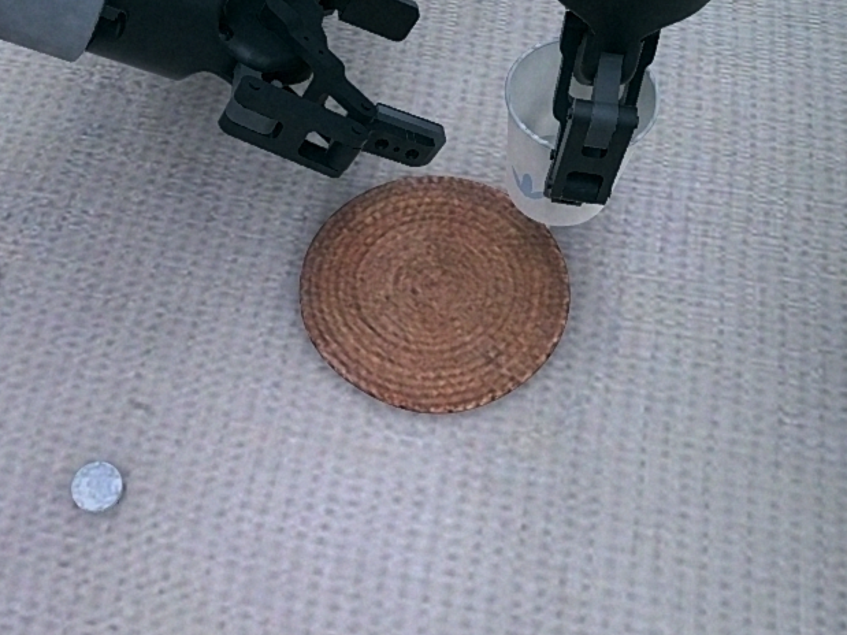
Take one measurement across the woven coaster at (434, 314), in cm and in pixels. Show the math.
Physical size ≈ 15.6 cm
Opposite edges: (335, 210), (532, 375)
Apparent size = √((532 − 335)² + (375 − 210)²) = 257 px
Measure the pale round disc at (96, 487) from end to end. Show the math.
Physical size ≈ 2.8 cm
Opposite edges: (78, 506), (116, 468)
Apparent size = √((116 − 78)² + (506 − 468)²) = 54 px
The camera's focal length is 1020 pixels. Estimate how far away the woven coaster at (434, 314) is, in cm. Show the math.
Distance = focal length × physical size / apparent size = 1020 × 15.6 / 257 = 61.9 cm
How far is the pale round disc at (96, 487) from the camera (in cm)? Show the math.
Distance = focal length × physical size / apparent size = 1020 × 2.8 / 54 = 52.9 cm
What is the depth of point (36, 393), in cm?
58.6
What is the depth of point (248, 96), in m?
0.412
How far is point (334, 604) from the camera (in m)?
0.525
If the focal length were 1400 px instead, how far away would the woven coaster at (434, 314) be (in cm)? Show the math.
Distance = focal length × physical size / apparent size = 1400 × 15.6 / 257 = 85.0 cm
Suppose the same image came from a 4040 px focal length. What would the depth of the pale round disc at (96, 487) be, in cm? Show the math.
Distance = focal length × physical size / apparent size = 4040 × 2.8 / 54 = 209.5 cm
